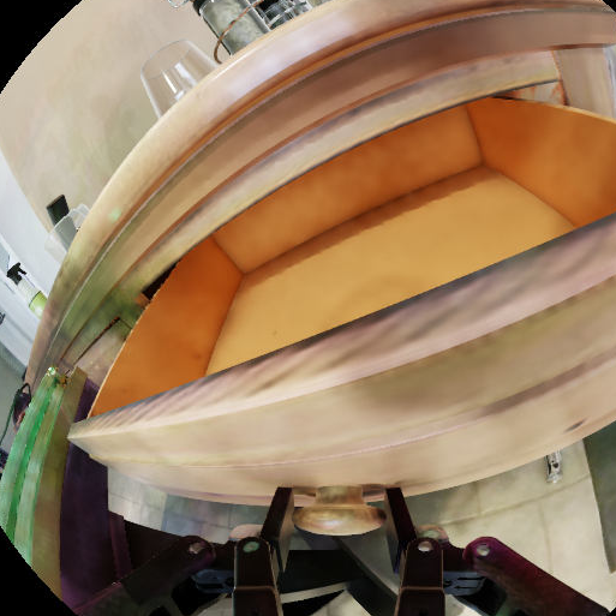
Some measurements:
end effector tip to the spice rack at (215, 53) distance	0.350m
